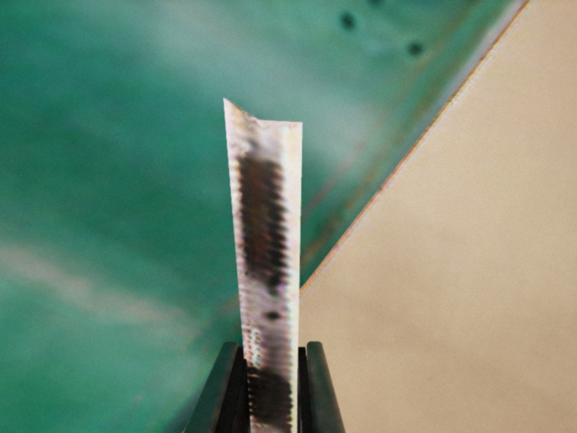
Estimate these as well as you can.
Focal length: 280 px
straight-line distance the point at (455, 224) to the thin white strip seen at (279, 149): 0.10 metres.
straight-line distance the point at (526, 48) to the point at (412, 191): 0.06 metres.
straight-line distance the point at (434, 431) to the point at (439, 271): 0.10 metres.
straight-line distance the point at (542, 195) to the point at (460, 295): 0.05 metres.
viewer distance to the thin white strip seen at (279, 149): 0.05 metres.
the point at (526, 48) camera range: 0.10 metres.
